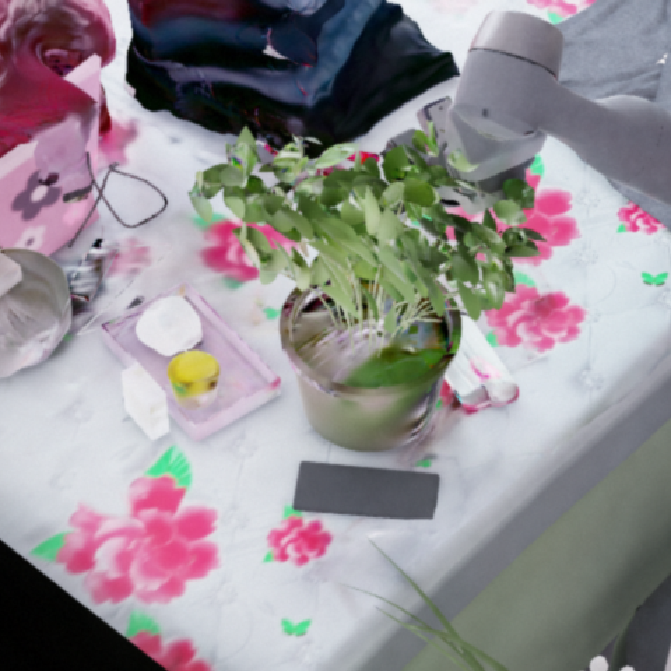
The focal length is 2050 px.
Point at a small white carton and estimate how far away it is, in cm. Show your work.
Location: (146, 408)
Endpoints: (121, 373), (169, 429)
Span in the image = √((169 - 121)² + (429 - 373)²) = 74 px
True span ≈ 8.9 cm
Depth = focal length · true span / span in the image = 2050 · 8.9 / 74 = 246.6 cm
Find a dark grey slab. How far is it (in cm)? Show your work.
Location: (415, 503)
Endpoints: (296, 485), (437, 497)
Span in the image = √((437 - 296)² + (497 - 485)²) = 142 px
True span ≈ 16.6 cm
Depth = focal length · true span / span in the image = 2050 · 16.6 / 142 = 239.6 cm
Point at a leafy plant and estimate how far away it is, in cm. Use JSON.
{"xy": [357, 327], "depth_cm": 241.3}
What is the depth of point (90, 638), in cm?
251.8
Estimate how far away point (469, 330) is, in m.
2.531
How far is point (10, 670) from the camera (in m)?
2.817
